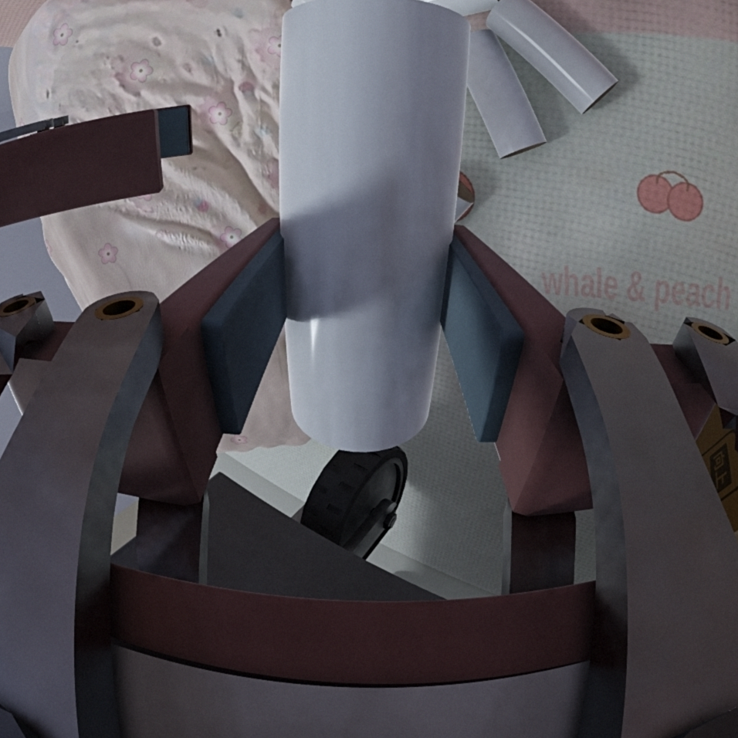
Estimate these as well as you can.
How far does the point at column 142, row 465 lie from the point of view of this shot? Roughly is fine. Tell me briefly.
It's about 5 cm away.
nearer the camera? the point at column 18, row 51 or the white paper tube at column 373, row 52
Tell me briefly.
The closer one is the white paper tube at column 373, row 52.
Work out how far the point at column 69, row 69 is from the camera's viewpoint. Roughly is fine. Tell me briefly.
Approximately 25 cm.
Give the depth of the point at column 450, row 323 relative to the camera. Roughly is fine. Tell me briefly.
Estimated at 8 cm.
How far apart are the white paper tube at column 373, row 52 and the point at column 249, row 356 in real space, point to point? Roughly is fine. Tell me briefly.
About 6 cm, straight-line.
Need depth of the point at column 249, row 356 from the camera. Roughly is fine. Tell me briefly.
6 cm.
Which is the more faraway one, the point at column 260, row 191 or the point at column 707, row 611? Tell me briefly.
The point at column 260, row 191 is farther.
